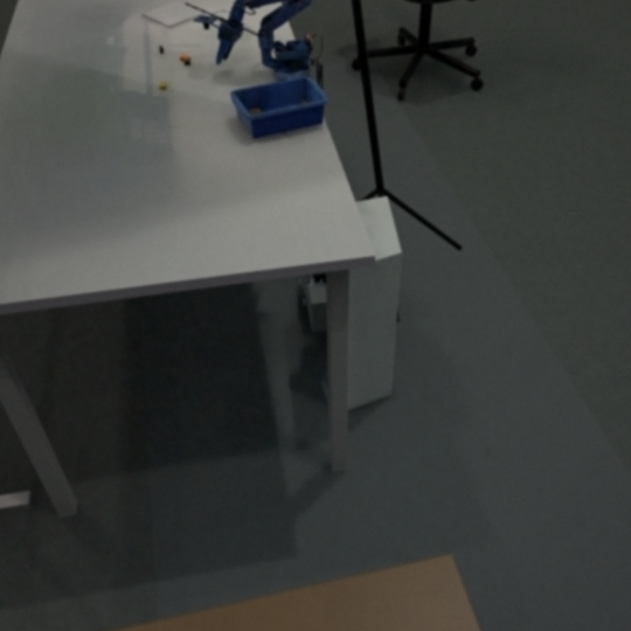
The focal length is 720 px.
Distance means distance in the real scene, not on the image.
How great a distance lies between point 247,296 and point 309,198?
930 mm

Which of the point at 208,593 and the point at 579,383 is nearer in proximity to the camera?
the point at 208,593

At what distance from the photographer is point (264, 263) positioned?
4.354 feet

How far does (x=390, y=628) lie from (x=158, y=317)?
160.0 centimetres

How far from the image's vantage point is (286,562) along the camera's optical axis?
169.7cm

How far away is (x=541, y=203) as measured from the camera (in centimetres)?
269.3

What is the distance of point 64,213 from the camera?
145.2cm

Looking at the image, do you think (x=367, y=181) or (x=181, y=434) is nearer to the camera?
(x=181, y=434)

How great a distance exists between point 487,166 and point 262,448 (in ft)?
5.188

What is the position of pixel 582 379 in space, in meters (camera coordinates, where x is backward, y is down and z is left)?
(-2.074, 0.184, -0.771)

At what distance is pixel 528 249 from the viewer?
250.2cm

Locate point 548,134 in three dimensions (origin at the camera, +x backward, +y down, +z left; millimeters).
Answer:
(-3048, -768, -991)

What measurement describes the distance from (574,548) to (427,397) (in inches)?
21.68

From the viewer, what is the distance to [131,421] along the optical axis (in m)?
2.007

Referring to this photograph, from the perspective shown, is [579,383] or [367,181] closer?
[579,383]

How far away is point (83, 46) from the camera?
201.8cm

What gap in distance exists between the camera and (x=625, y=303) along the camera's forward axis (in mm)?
2296
